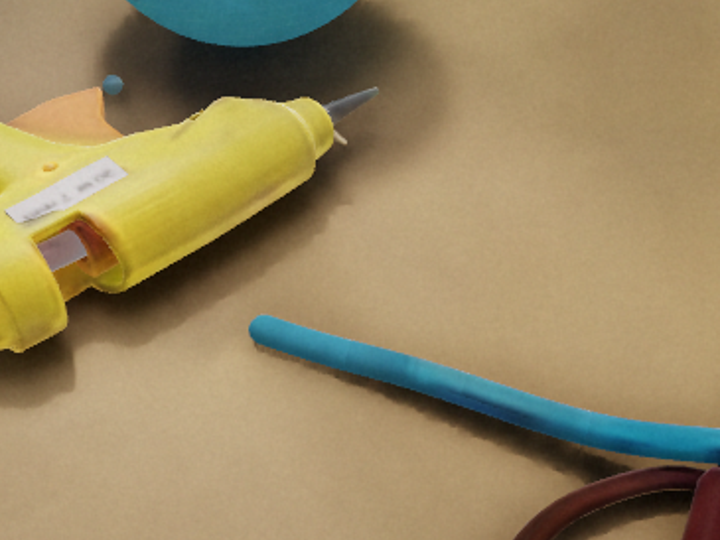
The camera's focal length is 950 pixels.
depth to the yellow hot glue gun near column 241, row 172 = 222 millimeters
depth at pixel column 115, row 10 = 315 millimeters
pixel column 267, row 52 camera range = 302 millimeters
pixel column 340, row 113 camera depth = 252 millimeters
which farther pixel column 176, row 422 or pixel column 602, row 231 = pixel column 602, row 231
pixel column 675, row 428 → the yellow hot glue gun near column 241, row 172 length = 108 millimeters
